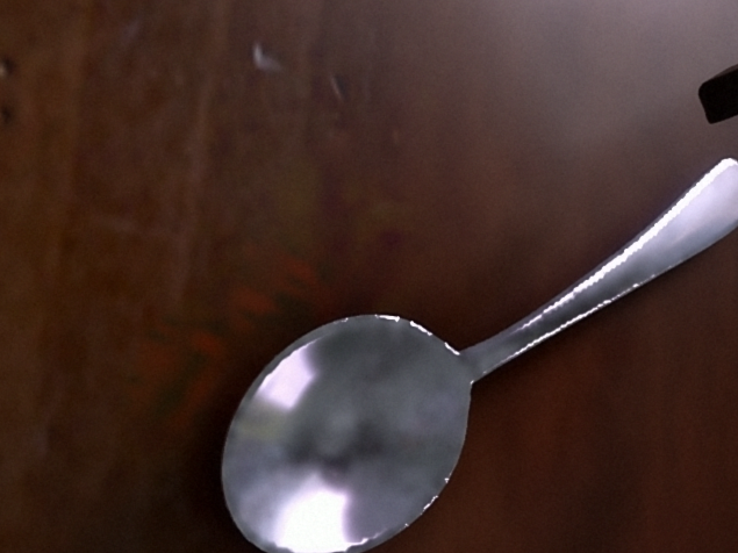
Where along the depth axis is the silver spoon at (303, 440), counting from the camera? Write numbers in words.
Five inches
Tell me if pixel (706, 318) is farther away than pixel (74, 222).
Yep
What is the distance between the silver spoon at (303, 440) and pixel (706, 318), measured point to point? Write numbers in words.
Four inches
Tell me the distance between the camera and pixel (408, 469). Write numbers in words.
Five inches
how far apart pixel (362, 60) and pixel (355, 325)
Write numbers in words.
Two inches
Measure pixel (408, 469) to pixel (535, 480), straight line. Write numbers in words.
One inch
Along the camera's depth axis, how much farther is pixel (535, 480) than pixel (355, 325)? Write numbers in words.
One inch
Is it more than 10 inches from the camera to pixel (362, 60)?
Nope
